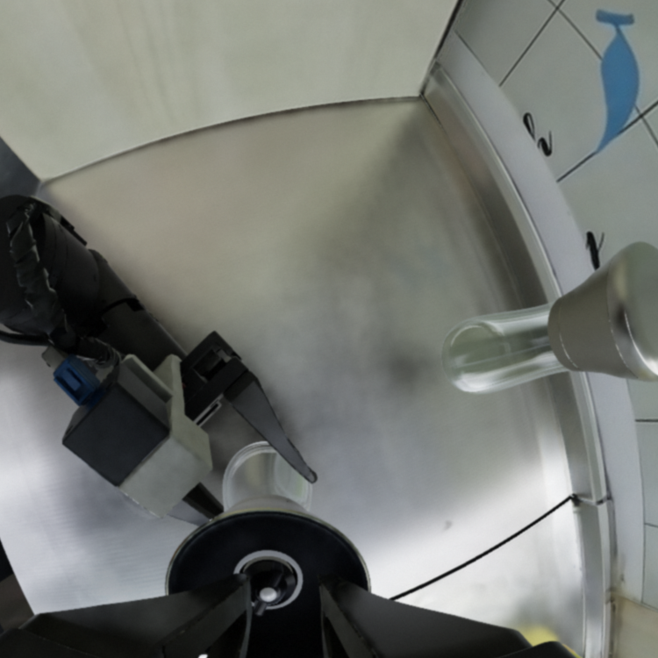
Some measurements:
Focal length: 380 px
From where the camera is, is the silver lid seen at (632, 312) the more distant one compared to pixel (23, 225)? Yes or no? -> Yes.
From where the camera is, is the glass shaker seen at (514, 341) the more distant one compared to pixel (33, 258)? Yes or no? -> Yes.
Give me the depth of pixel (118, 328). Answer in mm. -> 185 millimeters.
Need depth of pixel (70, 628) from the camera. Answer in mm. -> 28 millimeters.
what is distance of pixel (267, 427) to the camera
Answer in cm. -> 19.2 centimeters.
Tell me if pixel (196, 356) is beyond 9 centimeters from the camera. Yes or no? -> Yes.
